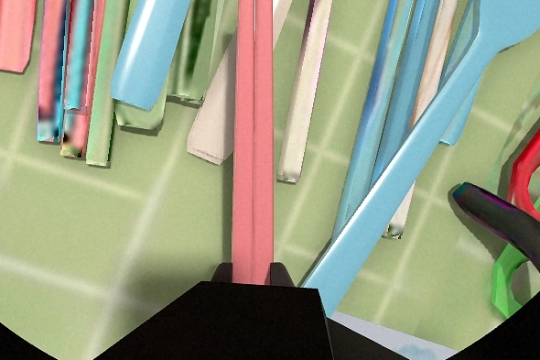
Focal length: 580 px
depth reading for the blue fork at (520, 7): 7.0 in
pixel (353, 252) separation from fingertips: 1.6 in
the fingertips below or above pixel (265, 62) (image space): below
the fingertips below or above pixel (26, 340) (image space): above
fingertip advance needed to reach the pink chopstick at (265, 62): 0.7 in
